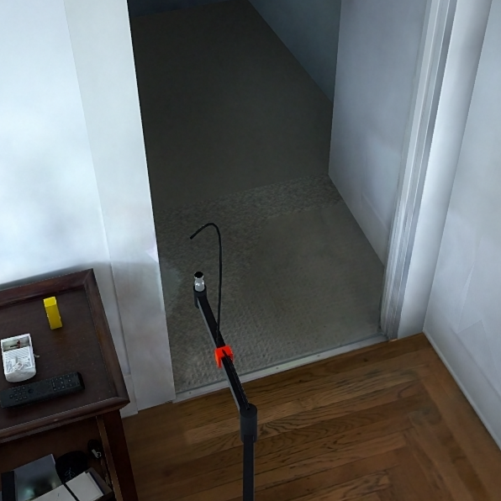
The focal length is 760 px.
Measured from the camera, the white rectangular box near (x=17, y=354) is 5.6 feet away.
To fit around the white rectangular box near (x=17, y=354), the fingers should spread 0.2 feet.
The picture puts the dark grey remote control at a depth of 5.5 feet.
